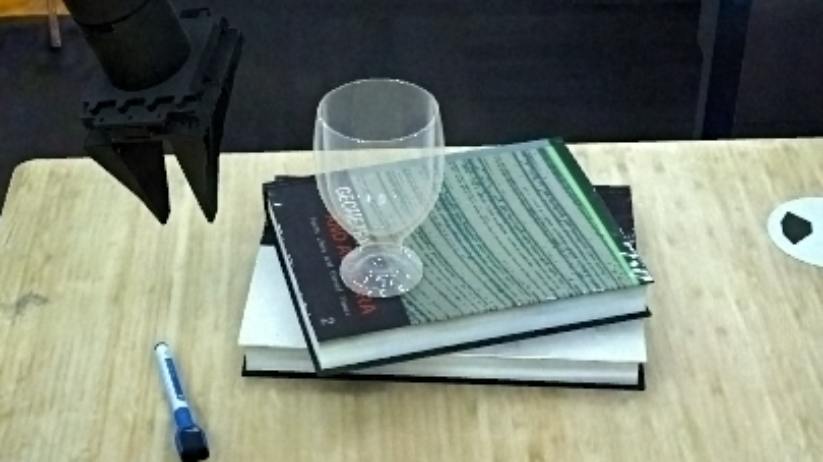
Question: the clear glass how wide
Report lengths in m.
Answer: 0.080 m

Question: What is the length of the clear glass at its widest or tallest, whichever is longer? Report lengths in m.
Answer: 0.148 m

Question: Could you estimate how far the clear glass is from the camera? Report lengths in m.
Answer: 1.022 m

